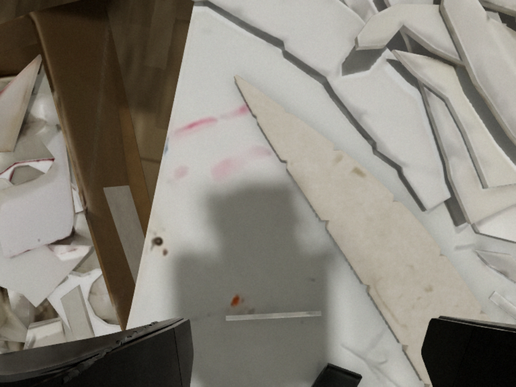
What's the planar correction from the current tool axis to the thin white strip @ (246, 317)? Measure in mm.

To line the gripper up with the thin white strip @ (246, 317) in its own frame, it should move 19 mm to the left and 173 mm down.

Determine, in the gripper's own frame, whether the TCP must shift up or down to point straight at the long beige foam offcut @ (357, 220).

In the gripper's frame, pointing straight at the long beige foam offcut @ (357, 220) requires the gripper to move down.

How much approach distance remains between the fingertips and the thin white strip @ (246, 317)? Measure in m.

Ignoring sideways offset, the thin white strip @ (246, 317) is ahead of the fingertips along the tool axis by 0.17 m.

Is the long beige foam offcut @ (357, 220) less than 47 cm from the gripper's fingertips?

yep

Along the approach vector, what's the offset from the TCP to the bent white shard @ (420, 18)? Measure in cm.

The approach depth from the fingertips to the bent white shard @ (420, 18) is about 21 cm.

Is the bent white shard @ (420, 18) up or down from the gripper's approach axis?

In the gripper's own frame, the vertical direction toward the bent white shard @ (420, 18) is up.

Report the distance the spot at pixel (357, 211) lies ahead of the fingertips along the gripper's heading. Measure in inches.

In the gripper's forward direction, the gap from the tips to the spot at pixel (357, 211) measures 8 in.

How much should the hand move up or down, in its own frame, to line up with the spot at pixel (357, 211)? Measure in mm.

In the gripper's own frame, the vertical correction needed to align with the spot at pixel (357, 211) is 101 mm down.

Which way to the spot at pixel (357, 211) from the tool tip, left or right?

The side of the gripper that the spot at pixel (357, 211) is on is the right.

